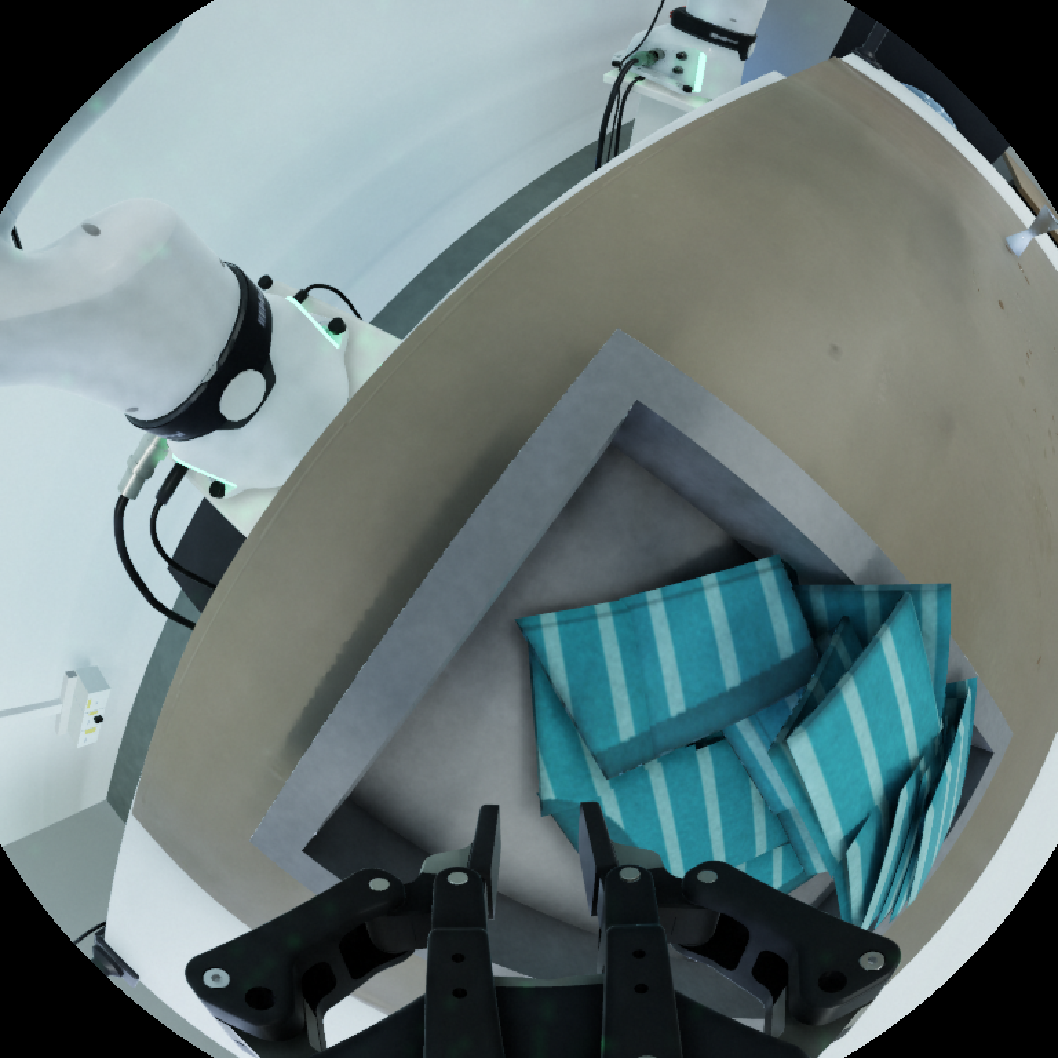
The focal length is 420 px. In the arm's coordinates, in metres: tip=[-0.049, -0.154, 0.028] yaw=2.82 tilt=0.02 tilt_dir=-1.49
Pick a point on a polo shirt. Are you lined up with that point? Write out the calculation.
Polo shirt: pixel (635, 699)
Going straight down, the gripper lands at: (537, 760)
Gap right in the picture ≈ 0.042 m
Gap up in the picture ≈ 0.032 m
Picture right, in the arm's axes = (cos(yaw), sin(yaw)) = (cos(2.82), sin(2.82)) = (-0.949, 0.316)
Picture up, in the arm's axes = (-sin(yaw), cos(yaw)) = (-0.316, -0.949)
Move = gap right × picture right + gap up × picture up = 0.042 × (-0.949, 0.316) + 0.032 × (-0.316, -0.949) = (-0.050, -0.017) m
Goal = tip + move = (-0.049, -0.154) + (-0.050, -0.017) = (-0.099, -0.171) m
Length of the move = √((-0.050)² + (-0.017)²) = 0.053 m
Lined up (within 0.02 m)? 0.053 ≥ 0.02, so no
